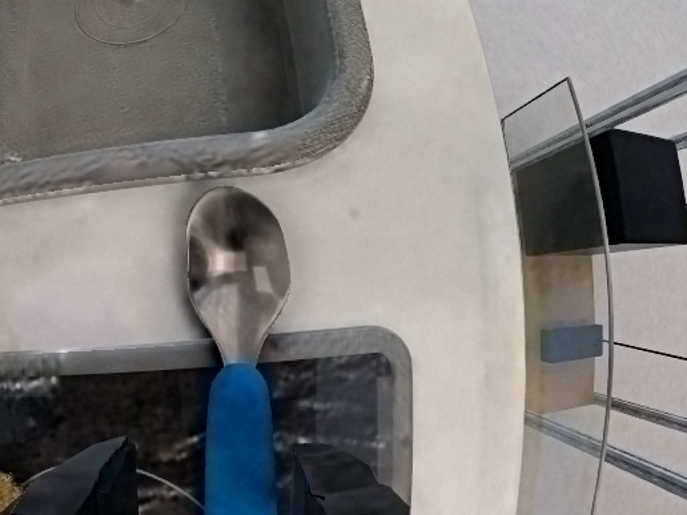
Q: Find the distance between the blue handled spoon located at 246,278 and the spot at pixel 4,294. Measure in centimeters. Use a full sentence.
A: Taking depth into account, the blue handled spoon located at 246,278 and the spot at pixel 4,294 are 8.0 cm apart.
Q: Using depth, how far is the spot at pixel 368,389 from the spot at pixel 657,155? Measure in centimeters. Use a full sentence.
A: Measured in 3D, the distance from the spot at pixel 368,389 to the spot at pixel 657,155 is 69.9 cm.
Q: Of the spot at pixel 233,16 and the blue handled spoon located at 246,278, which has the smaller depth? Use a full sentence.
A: Of the spot at pixel 233,16 and the blue handled spoon located at 246,278, the camera is closer to the blue handled spoon located at 246,278.
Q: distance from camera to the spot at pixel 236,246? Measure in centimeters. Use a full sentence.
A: The distance from the camera to the spot at pixel 236,246 is 13.5 cm.
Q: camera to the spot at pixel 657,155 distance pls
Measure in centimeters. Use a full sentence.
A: The distance between the lens and the spot at pixel 657,155 is 60.9 cm.
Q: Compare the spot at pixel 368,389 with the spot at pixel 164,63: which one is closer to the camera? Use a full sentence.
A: From the camera's viewpoint, the closer of the spot at pixel 368,389 and the spot at pixel 164,63 is the spot at pixel 368,389.
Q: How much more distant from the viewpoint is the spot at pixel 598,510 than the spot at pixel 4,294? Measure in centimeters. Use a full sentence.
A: Behind the spot at pixel 4,294, at a greater camera distance, sits the spot at pixel 598,510, by 82.1 cm.
